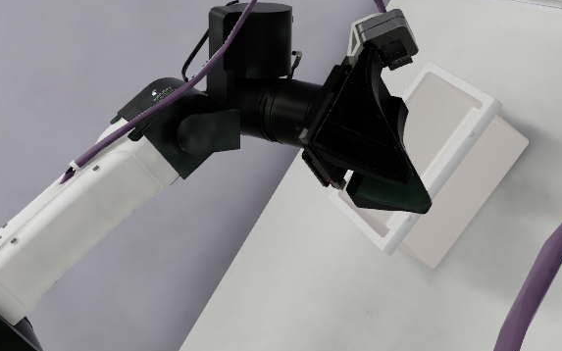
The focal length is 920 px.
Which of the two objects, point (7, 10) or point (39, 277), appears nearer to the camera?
point (39, 277)

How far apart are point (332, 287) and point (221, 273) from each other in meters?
0.276

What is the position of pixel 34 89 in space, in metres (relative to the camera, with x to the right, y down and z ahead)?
(-0.282, -0.099, 1.078)

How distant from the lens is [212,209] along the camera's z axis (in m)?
1.229

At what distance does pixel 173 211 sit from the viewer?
3.947 ft

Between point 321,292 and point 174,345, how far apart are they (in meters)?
0.309

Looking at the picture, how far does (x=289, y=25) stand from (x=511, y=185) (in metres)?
0.279

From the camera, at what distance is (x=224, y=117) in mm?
771

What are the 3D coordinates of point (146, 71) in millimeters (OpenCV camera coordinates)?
(-163, -127, 1133)

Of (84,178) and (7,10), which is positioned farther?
(7,10)

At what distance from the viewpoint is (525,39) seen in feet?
3.203

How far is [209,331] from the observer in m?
1.162

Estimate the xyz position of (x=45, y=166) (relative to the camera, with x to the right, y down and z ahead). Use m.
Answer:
(-0.277, -0.011, 1.109)

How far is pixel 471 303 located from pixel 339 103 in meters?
0.261

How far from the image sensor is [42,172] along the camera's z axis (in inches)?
43.68

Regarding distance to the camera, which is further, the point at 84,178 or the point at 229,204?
the point at 229,204

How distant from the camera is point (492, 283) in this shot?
856 millimetres

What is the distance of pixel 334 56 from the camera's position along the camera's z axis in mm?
1250

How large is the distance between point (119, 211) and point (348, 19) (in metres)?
0.577

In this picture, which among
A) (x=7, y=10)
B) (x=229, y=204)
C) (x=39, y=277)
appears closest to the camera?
(x=39, y=277)

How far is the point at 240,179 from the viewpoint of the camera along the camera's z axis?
48.67 inches

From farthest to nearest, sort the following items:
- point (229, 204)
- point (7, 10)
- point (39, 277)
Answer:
point (229, 204) → point (7, 10) → point (39, 277)

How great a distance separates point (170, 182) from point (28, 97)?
372mm
